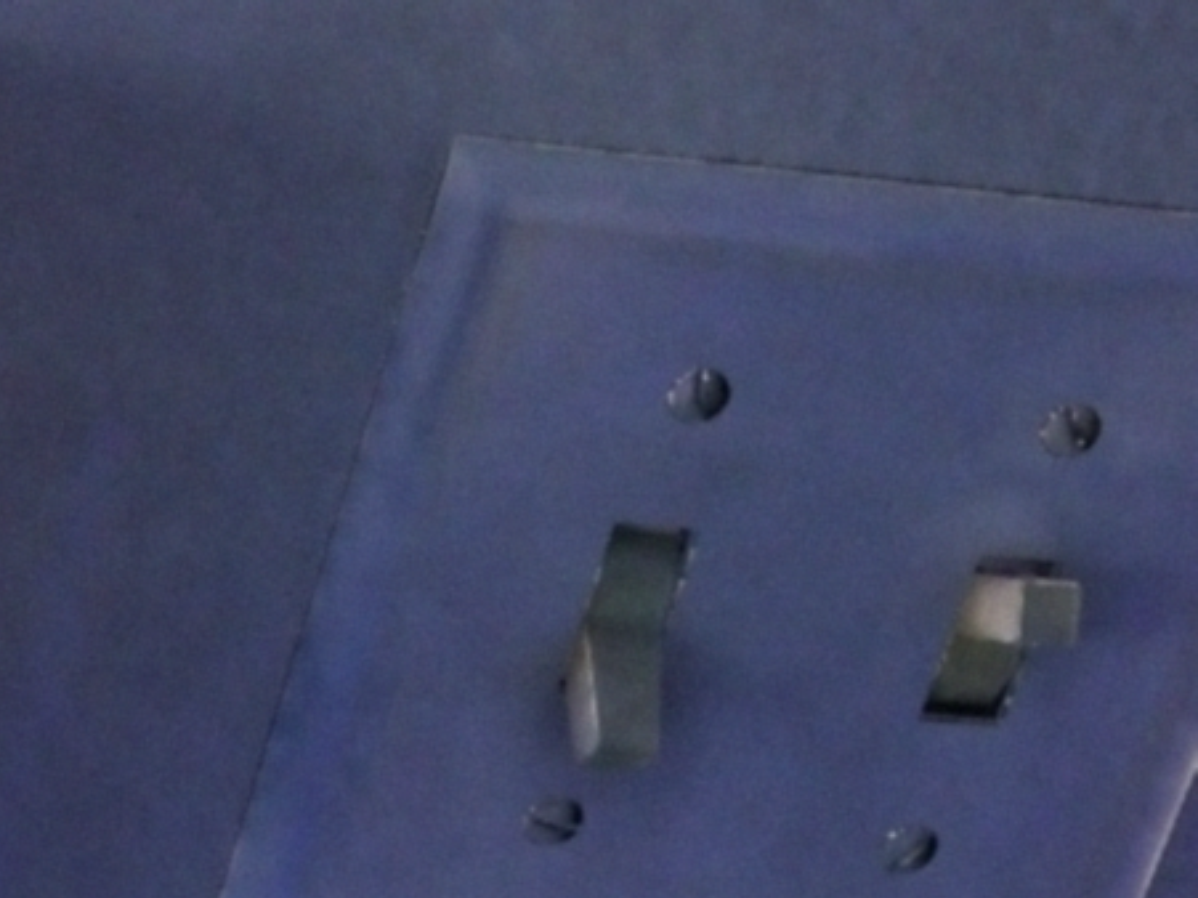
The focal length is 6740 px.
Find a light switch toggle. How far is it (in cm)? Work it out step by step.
Position in the image: (614, 638)
Edges: (574, 641), (661, 651)
Apparent span = sqrt((661 - 574)^2 + (651 - 641)^2) = 88 px
Actual span ≈ 1.0 cm
Distance from the camera = focal length * actual span / apparent span = 6740 * 1.0 / 88 = 76.6 cm
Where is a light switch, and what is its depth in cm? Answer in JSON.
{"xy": [989, 891], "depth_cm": 80.5}
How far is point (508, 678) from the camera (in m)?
0.768
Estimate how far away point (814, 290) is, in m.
0.744
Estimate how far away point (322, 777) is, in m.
0.770
